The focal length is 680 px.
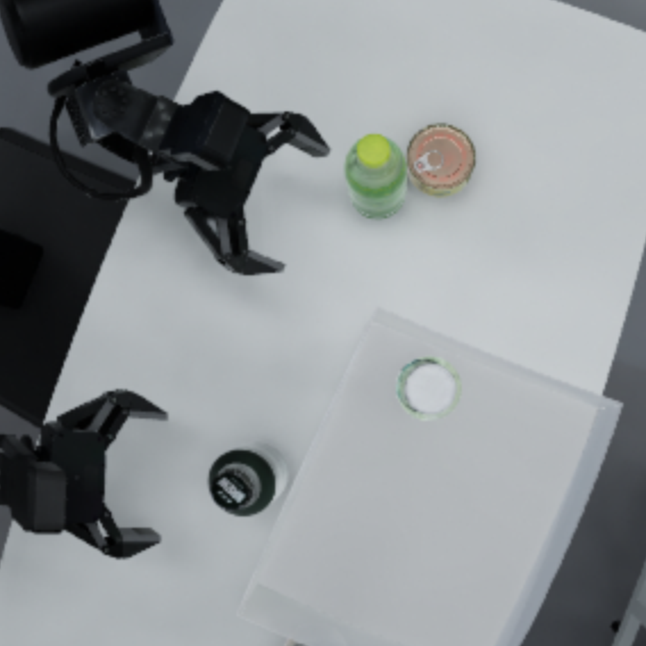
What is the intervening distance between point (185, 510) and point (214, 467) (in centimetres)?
13.0

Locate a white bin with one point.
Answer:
(371, 567)

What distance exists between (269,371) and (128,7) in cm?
40.1

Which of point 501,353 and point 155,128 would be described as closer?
point 155,128

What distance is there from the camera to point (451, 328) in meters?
0.717

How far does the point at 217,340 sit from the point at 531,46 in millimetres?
497

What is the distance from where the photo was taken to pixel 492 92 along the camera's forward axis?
731mm

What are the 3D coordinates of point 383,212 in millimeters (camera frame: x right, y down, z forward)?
(63, -115, 702)

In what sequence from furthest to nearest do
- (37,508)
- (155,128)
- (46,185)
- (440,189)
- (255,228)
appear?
(46,185) > (255,228) > (440,189) > (155,128) > (37,508)

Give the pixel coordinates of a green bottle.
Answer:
(369, 189)

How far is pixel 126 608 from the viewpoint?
2.396 ft

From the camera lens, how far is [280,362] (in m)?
0.733

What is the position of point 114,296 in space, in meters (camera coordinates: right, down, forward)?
(-0.238, -0.025, 0.759)

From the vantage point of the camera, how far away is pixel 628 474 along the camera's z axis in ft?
4.655

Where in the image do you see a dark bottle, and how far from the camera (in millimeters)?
(271, 467), 642 millimeters

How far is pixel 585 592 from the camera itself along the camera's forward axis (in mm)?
1409

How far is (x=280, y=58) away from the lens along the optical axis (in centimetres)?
76.1

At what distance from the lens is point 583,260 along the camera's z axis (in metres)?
0.706

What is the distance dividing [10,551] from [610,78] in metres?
0.919

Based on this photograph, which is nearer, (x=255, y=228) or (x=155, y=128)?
(x=155, y=128)
